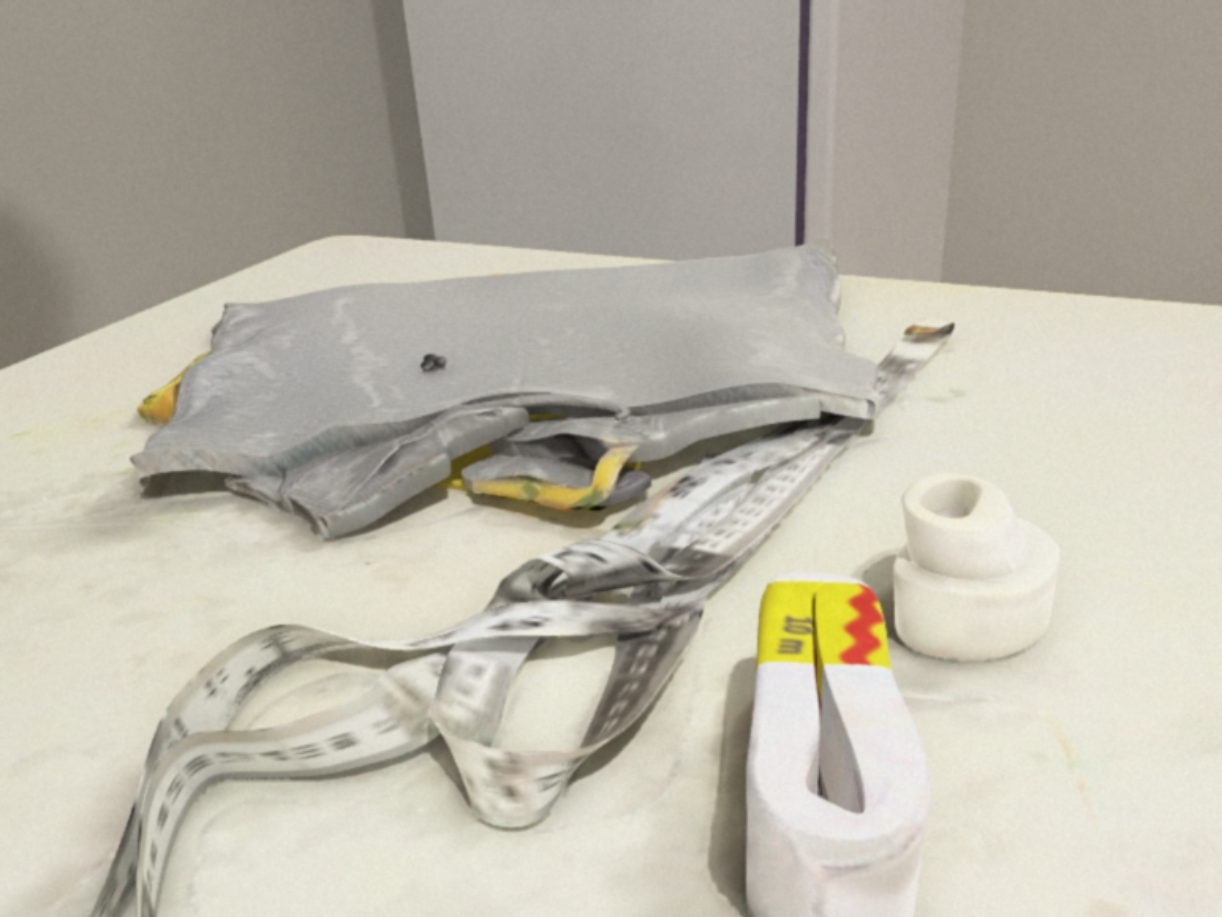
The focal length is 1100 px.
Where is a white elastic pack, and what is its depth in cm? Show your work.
Location: (829, 867)
Edges: (746, 785), (931, 785)
Size in pixels = 931 - 746 = 185 px
True size ~ 3.7 cm
Distance = focal length * true size / size in pixels = 1100 * 3.7 / 185 = 22.0 cm
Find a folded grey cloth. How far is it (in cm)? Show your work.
Location: (625, 345)
Edges: (148, 438), (845, 338)
Size in pixels = sqrt((845 - 148)**2 + (438 - 338)**2) = 704 px
True size ~ 31.0 cm
Distance = focal length * true size / size in pixels = 1100 * 31.0 / 704 = 48.4 cm
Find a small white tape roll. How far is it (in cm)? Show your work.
Location: (973, 581)
Edges: (965, 660), (986, 480)
Size in pixels = sqrt((986 - 965)**2 + (660 - 480)**2) = 181 px
True size ~ 5.4 cm
Distance = focal length * true size / size in pixels = 1100 * 5.4 / 181 = 32.8 cm
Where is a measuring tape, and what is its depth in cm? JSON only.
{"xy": [419, 707], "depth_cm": 30.0}
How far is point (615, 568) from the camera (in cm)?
33.7
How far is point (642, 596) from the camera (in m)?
0.355
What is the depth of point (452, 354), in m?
0.530
